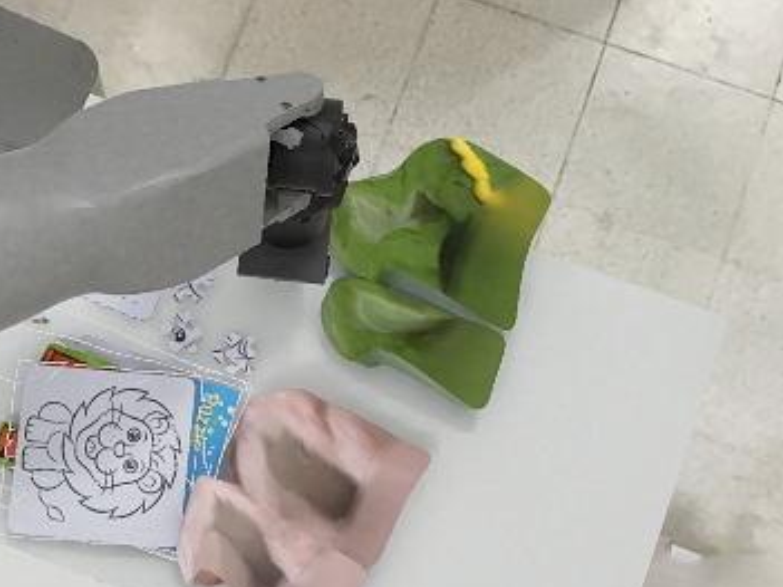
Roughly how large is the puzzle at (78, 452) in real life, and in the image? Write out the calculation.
Physical span ≈ 15.2 cm
Endpoints: (4, 446), (196, 464)
Span in pixels = √((196 - 4)² + (464 - 446)²) = 193 px
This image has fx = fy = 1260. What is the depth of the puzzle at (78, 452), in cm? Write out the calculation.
Distance = focal length · physical span / span in pixels = 1260 · 15.2 / 193 = 99.2 cm
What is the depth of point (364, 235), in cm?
100.2
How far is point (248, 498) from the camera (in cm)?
97.4
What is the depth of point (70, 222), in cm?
71.9
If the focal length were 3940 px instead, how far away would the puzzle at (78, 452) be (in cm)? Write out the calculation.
Distance = focal length · physical span / span in pixels = 3940 · 15.2 / 193 = 310.3 cm
